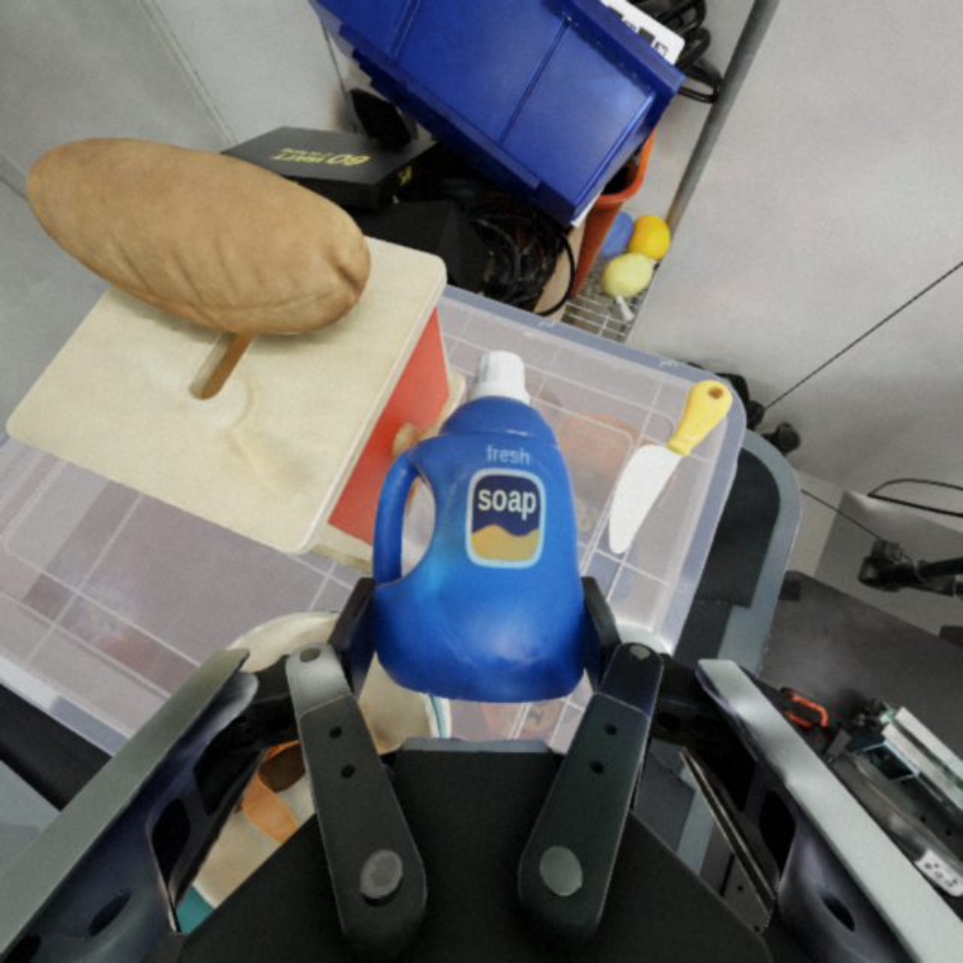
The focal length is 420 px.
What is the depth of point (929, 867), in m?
0.413
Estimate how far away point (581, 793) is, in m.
0.070
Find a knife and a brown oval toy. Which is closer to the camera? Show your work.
Knife: pixel (656, 462), depth ≈ 26.8 cm
Brown oval toy: pixel (243, 249), depth ≈ 13.5 cm
Comparison: 13.5 < 26.8
Answer: brown oval toy
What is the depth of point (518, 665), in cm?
11.8
